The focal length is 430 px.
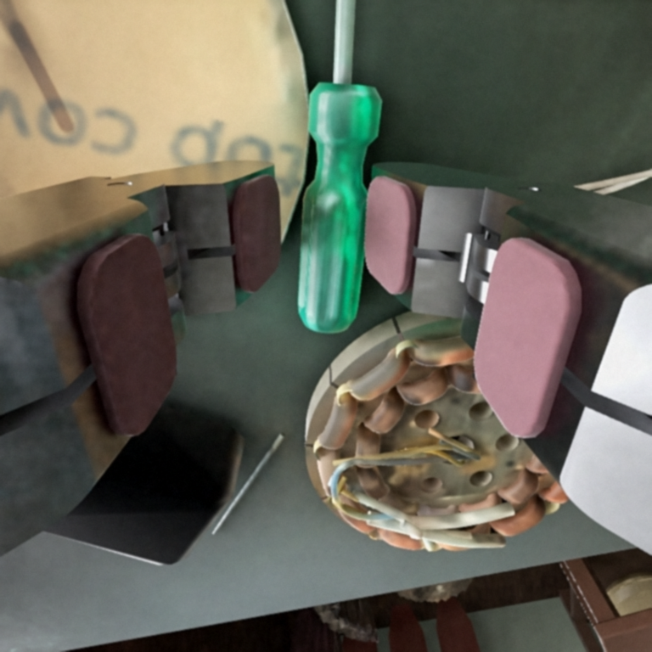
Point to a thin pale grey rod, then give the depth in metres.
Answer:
[271, 449], 0.214 metres

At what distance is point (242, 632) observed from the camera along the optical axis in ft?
4.24

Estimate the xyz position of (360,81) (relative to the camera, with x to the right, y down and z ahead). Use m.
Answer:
(0.012, -0.082, 0.144)

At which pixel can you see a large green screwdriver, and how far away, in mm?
(340, 170), 139 mm

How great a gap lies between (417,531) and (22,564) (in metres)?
0.24

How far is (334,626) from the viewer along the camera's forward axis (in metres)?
1.37

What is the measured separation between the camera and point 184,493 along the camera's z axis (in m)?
0.17

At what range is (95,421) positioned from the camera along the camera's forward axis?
6.0cm

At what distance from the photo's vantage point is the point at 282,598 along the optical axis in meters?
0.28

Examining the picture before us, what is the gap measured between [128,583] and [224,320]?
0.20 meters

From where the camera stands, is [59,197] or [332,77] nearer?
[59,197]

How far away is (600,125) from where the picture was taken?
0.15 meters

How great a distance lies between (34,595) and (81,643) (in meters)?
0.06

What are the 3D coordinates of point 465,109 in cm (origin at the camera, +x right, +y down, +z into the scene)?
(4.8, -7.5, 14.8)

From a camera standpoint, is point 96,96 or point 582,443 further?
point 96,96

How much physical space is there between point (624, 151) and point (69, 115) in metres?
0.19

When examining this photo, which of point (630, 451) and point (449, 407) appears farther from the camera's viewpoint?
point (449, 407)

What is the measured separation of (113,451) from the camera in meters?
0.07

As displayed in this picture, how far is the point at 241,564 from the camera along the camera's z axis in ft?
0.85
